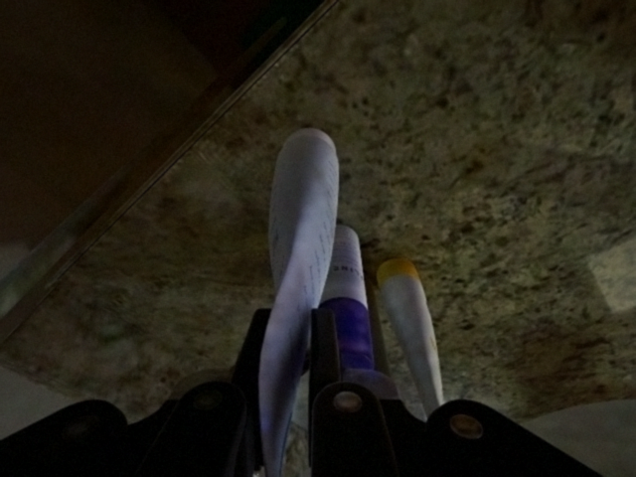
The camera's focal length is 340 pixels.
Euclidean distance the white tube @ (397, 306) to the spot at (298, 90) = 16.3 centimetres.
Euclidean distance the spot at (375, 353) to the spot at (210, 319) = 18.8 centimetres.
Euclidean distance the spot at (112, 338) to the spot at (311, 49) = 31.7 centimetres.
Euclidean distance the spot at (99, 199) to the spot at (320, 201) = 28.4 centimetres.
